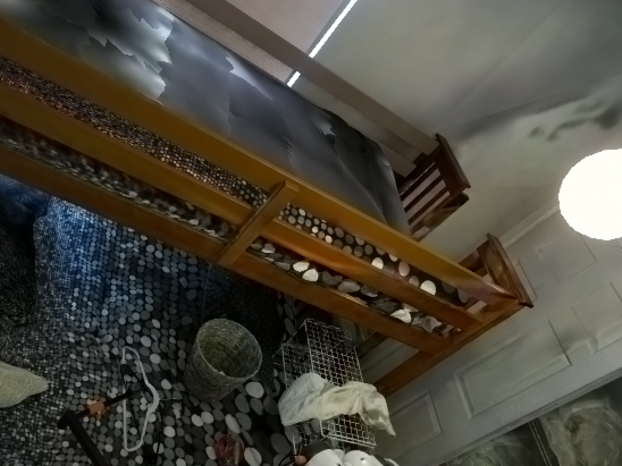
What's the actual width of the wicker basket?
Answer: 1 foot
